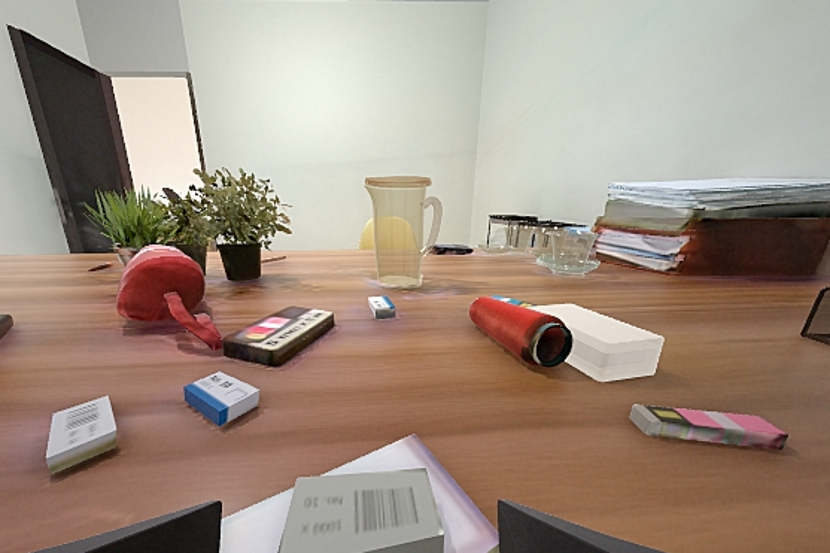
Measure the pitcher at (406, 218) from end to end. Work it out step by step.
Physical span ≈ 20.3 cm
Endpoints: (400, 176), (416, 287)
Span in pixels = sqrt((416 - 400)^2 + (287 - 176)^2) = 112 px
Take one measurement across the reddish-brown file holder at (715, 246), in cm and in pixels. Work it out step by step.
Physical span ≈ 12.3 cm
Endpoints: (715, 275), (716, 219)
Span in pixels = sqrt((716 - 715)^2 + (275 - 219)^2) = 56 px
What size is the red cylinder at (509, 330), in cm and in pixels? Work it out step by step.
Physical span ≈ 11.0 cm
Endpoints: (471, 319), (572, 349)
Span in pixels = sqrt((572 - 471)^2 + (349 - 319)^2) = 105 px
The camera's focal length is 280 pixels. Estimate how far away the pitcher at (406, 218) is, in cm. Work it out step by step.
Depth = focal length * physical span / span in pixels = 280 * 20.3 / 112 = 50.8 cm
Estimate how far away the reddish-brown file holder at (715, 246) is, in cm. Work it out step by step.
Depth = focal length * physical span / span in pixels = 280 * 12.3 / 56 = 61.5 cm
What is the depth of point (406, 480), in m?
0.116
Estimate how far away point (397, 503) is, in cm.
10.7
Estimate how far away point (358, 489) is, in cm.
11.3
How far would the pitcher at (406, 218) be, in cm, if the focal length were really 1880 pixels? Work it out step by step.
Depth = focal length * physical span / span in pixels = 1880 * 20.3 / 112 = 340.8 cm
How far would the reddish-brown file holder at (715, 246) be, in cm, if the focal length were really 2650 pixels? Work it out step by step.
Depth = focal length * physical span / span in pixels = 2650 * 12.3 / 56 = 582.1 cm
